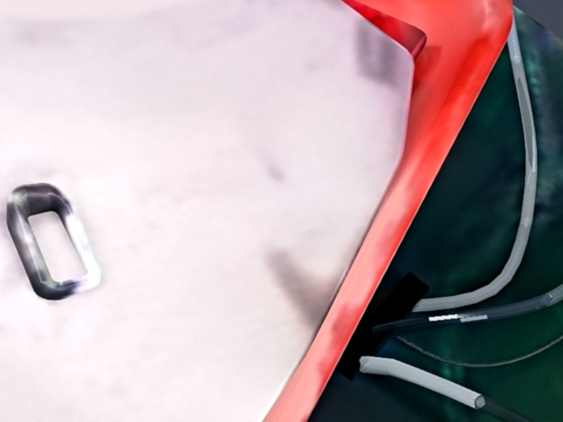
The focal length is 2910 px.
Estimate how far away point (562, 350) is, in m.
1.05
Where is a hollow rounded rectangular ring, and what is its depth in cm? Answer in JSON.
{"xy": [20, 203], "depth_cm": 95.4}
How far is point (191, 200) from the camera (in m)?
0.97
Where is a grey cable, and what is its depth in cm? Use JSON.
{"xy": [464, 365], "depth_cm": 104.8}
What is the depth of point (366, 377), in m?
1.05
